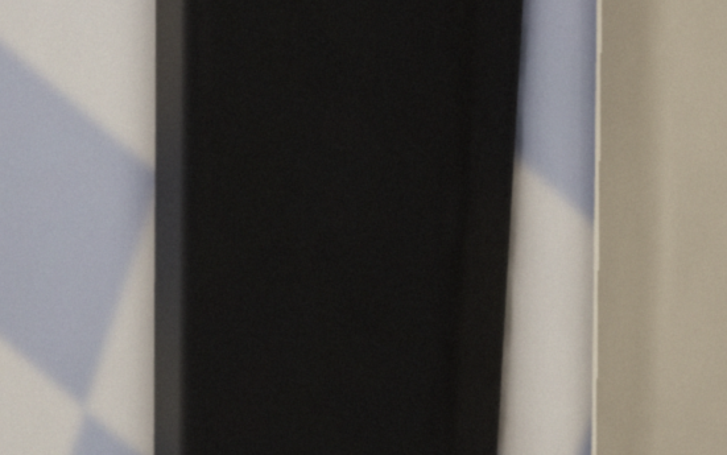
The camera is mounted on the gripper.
What distance is the black remote near (360, 197) from the camera at, in centimeters? Answer in JSON. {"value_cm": 16.6}
how far is the black remote near (360, 197) from the point at (443, 87) in real life
(Unit: centimeters) Answer in JSON. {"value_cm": 1.6}
I want to know how far the point at (455, 240) is from the camera. (Unit: centimeters) Answer in JSON. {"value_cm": 16.7}
In this photo, does the point at (283, 206) lie less than 10 cm from the point the shot was taken from? Answer in JSON. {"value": false}
What's the camera's distance to the point at (475, 451), in centimeters? Answer in JSON. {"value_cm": 17.7}
